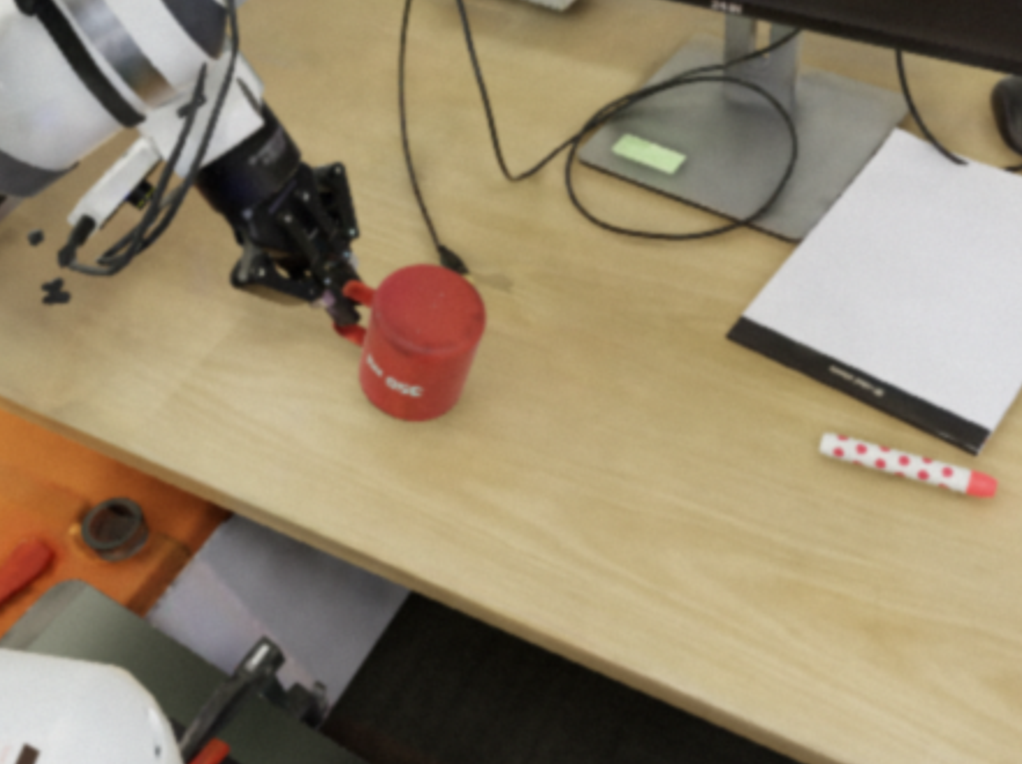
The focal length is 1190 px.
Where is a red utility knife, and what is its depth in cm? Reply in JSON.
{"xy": [5, 586], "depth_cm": 113.3}
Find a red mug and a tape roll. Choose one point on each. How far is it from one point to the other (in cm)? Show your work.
Red mug: pixel (439, 309), depth ≈ 86.6 cm
Tape roll: pixel (112, 519), depth ≈ 117.3 cm
Gap in the image plane ≈ 39.8 cm
Depth gap = 117.3 − 86.6 = 30.7 cm
Distance = √(gap in the image plane² + depth gap²) = √(39.8² + 30.7²) = 50.3 cm
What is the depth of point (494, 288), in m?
1.037
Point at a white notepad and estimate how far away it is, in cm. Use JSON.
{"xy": [949, 313], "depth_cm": 96.1}
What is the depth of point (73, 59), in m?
0.635
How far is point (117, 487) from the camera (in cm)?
121.0
